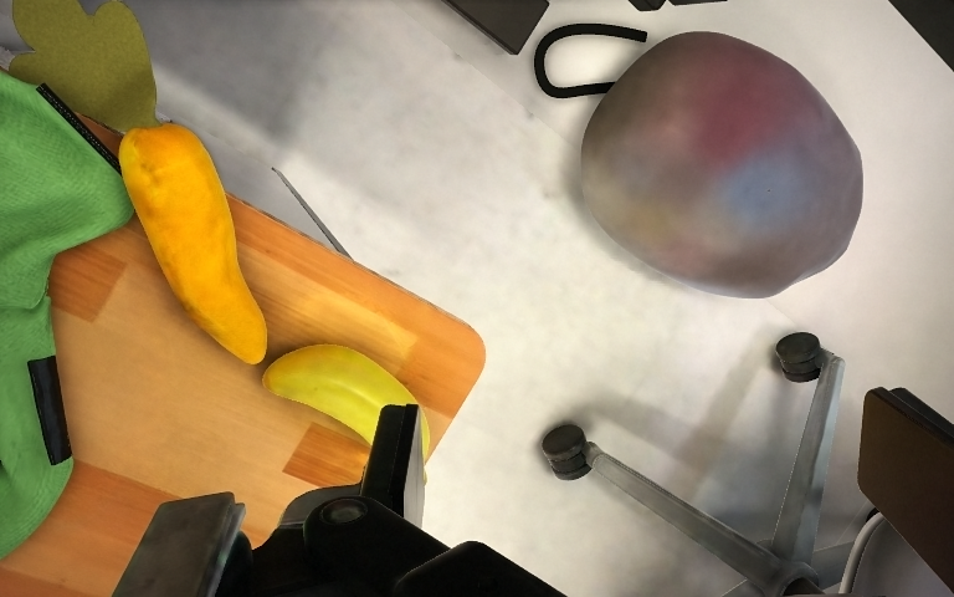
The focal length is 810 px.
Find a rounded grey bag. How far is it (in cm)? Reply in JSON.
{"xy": [717, 167], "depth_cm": 92.1}
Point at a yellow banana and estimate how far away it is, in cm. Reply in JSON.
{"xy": [342, 387], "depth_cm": 36.1}
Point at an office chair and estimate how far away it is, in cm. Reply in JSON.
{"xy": [763, 564], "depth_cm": 107.3}
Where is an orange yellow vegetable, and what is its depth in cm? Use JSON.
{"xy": [186, 225], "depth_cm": 32.1}
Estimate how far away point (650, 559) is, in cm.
126.8
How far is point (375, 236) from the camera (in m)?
0.979
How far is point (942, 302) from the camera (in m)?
1.323
